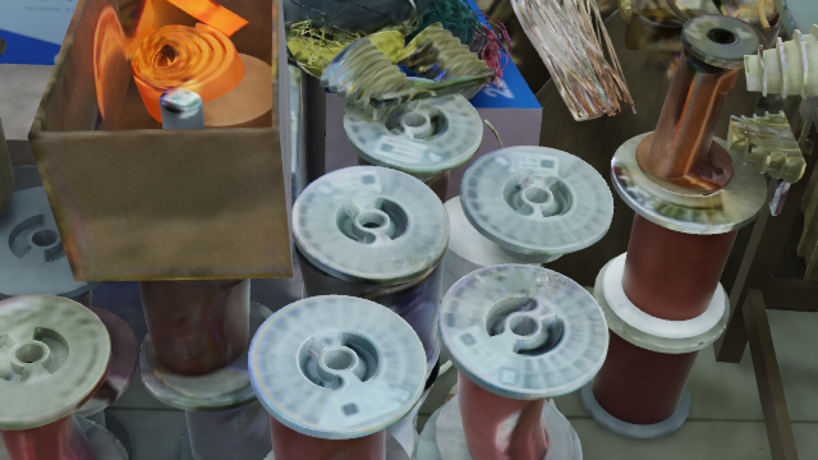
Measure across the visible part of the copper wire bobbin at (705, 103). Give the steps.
Actual span ≈ 23.5 cm
Opposite edges: (673, 191), (738, 19)
Apparent span = √((738 - 673)² + (191 - 19)²) = 184 px
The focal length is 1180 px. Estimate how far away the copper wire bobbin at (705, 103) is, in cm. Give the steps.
Depth = focal length × actual span / apparent span = 1180 × 23.5 / 184 = 150.7 cm
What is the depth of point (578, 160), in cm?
158.9
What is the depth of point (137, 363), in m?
1.60
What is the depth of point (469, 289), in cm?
140.5
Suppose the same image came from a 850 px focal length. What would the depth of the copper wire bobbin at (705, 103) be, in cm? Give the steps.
Depth = focal length × actual span / apparent span = 850 × 23.5 / 184 = 108.6 cm
